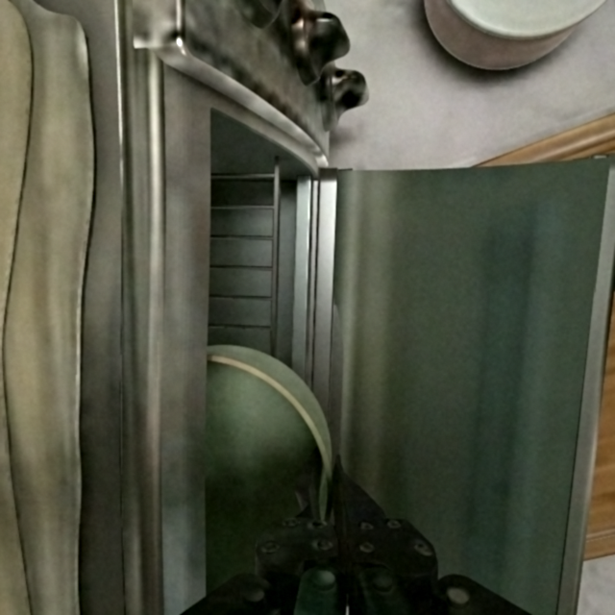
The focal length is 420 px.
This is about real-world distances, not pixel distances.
* **the spot at pixel (x=198, y=157)–the spot at pixel (x=425, y=22) distance:** 0.250 m
* **the spot at pixel (x=414, y=411)–the spot at pixel (x=570, y=534) distance:** 0.110 m
* **the spot at pixel (x=197, y=363)–the spot at pixel (x=48, y=350) distance:** 0.048 m
* **distance from camera to the spot at pixel (x=570, y=534):** 0.250 m
* **the spot at pixel (x=414, y=411) depth:** 0.289 m
* **lens-to-spot at pixel (x=197, y=363) distance:** 0.156 m
